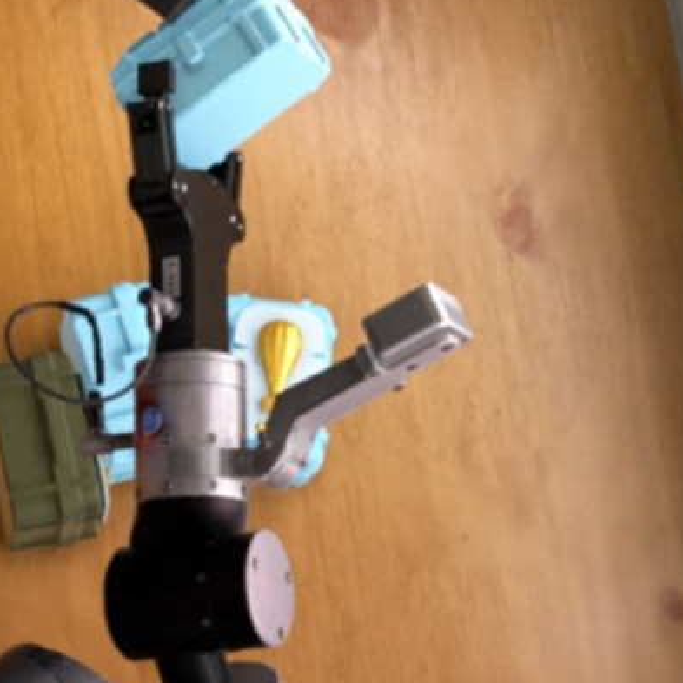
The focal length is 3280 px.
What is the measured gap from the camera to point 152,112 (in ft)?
5.390

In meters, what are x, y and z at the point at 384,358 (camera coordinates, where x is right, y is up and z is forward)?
(0.021, -0.008, 1.599)

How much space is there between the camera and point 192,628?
1601mm

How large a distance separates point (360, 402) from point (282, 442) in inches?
1.77

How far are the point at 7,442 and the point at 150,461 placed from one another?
157 millimetres

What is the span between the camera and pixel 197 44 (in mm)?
1659

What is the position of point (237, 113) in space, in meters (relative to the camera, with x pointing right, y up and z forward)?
(-0.053, 0.117, 1.683)

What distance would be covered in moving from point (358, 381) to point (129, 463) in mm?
231

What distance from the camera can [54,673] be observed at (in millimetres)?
1521

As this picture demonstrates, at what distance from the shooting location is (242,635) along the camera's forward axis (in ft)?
5.239

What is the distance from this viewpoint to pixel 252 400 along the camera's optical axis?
1794 millimetres

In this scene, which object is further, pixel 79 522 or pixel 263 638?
pixel 79 522

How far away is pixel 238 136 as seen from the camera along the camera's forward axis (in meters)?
1.703

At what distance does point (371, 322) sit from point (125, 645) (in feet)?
0.655

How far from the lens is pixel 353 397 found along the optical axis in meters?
1.617

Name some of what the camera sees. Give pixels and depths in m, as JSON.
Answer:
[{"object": "blue case", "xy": [230, 30], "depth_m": 1.657}]

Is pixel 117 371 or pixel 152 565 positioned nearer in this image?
pixel 152 565
